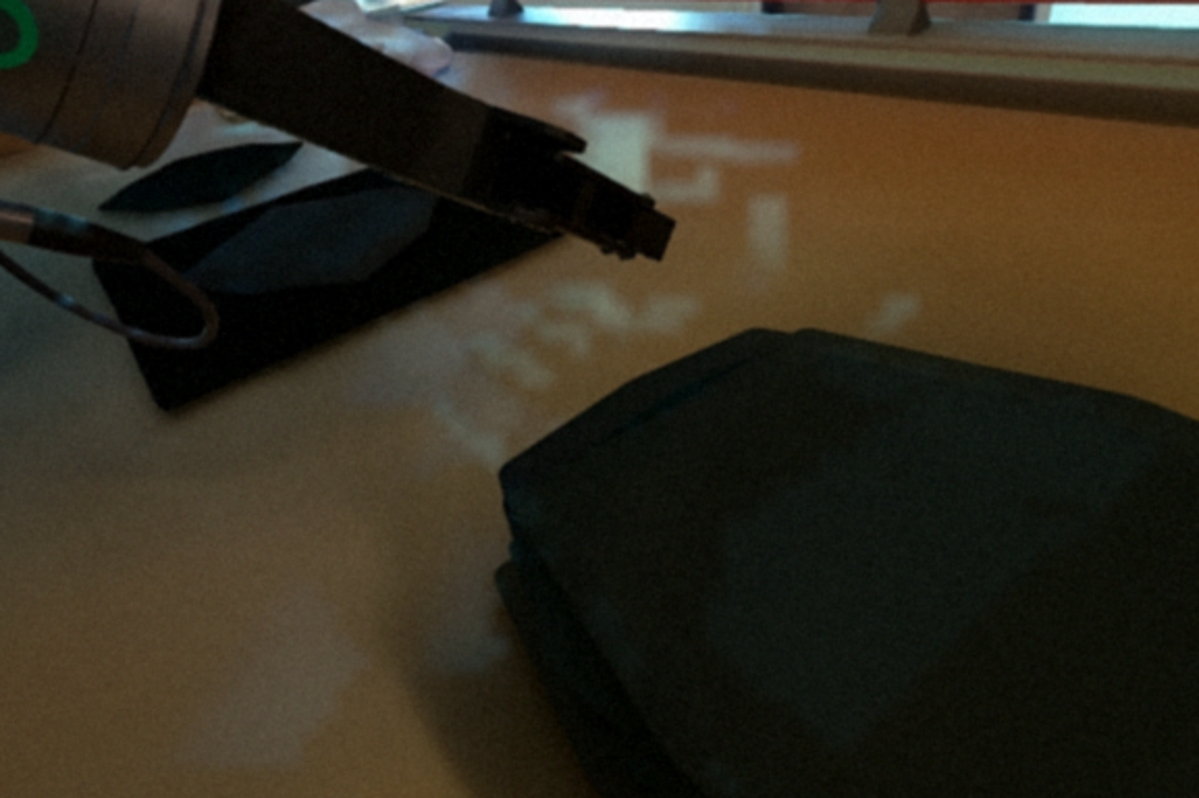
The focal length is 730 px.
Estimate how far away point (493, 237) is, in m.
0.551
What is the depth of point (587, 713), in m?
0.189
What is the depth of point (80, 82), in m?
0.135
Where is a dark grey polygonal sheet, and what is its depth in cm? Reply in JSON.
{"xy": [258, 262], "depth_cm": 55.2}
